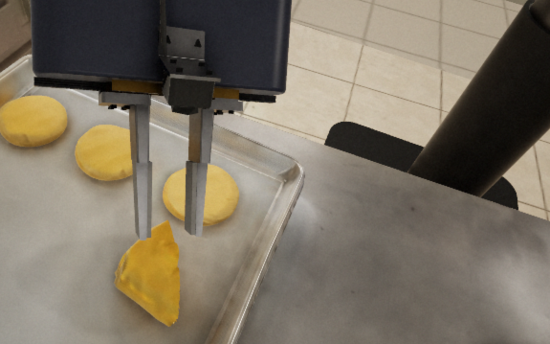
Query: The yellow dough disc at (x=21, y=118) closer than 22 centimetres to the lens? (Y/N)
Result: N
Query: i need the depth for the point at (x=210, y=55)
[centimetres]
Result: 24.4 centimetres
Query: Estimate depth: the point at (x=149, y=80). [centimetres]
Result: 23.0 centimetres
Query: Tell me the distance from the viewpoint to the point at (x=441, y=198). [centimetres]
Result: 55.4 centimetres
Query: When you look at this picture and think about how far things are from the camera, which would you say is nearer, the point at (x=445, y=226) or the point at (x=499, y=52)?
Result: the point at (x=445, y=226)
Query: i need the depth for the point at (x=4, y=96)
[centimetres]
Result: 46.9 centimetres
